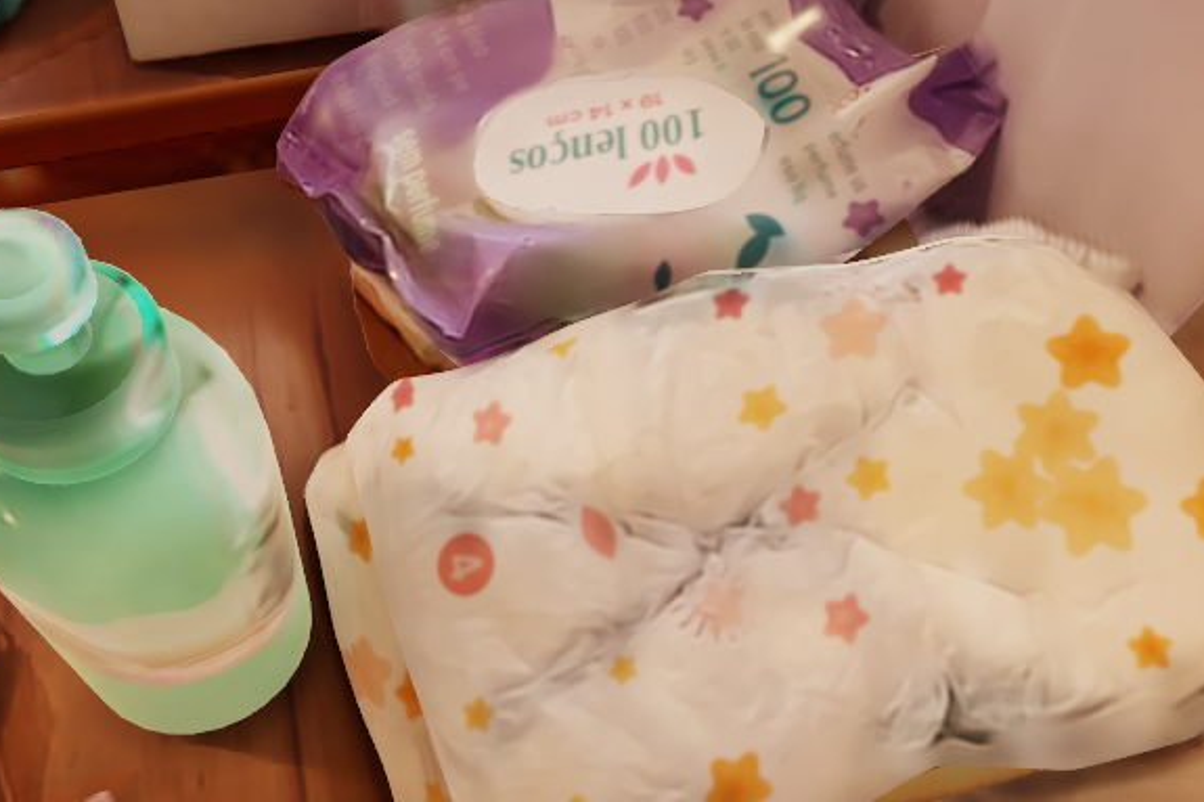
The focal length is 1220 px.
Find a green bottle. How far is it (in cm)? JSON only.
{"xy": [160, 602], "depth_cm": 22.5}
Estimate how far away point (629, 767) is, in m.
0.252
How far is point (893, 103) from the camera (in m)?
0.381
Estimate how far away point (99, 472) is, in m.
0.196
